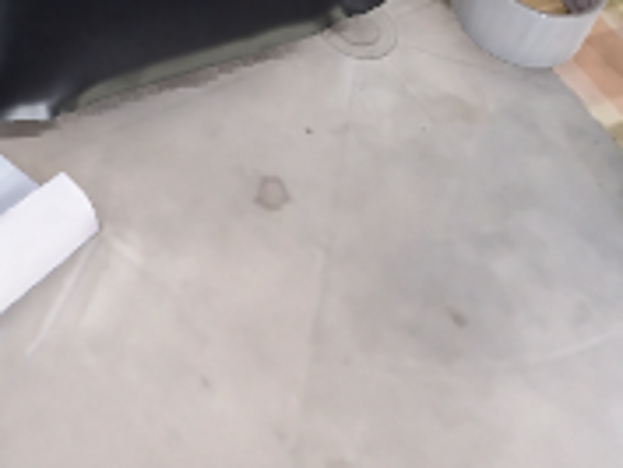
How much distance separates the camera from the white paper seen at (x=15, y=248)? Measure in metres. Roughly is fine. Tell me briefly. Approximately 0.94 meters.
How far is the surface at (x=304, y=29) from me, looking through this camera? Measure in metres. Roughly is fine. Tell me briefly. Close to 1.08 meters.
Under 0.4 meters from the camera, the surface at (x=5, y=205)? no
